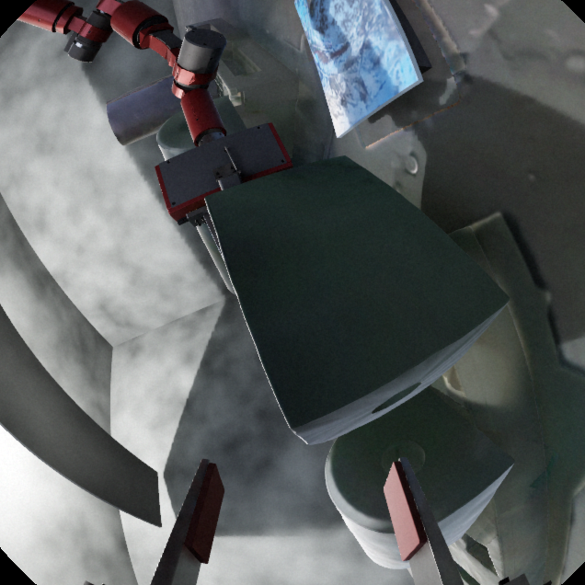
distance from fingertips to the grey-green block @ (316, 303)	3.7 in
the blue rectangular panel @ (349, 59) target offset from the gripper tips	2.5 in to the right, 12.8 in up, 9.9 in forward
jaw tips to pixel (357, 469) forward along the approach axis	3.8 in
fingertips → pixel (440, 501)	6.6 in
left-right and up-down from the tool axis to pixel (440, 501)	4.7 in to the right, 4.4 in down
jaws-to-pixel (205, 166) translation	4.5 in to the left, 6.9 in up, 9.7 in forward
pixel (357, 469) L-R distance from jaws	2.2 in to the right
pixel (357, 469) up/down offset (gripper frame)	4.9 in down
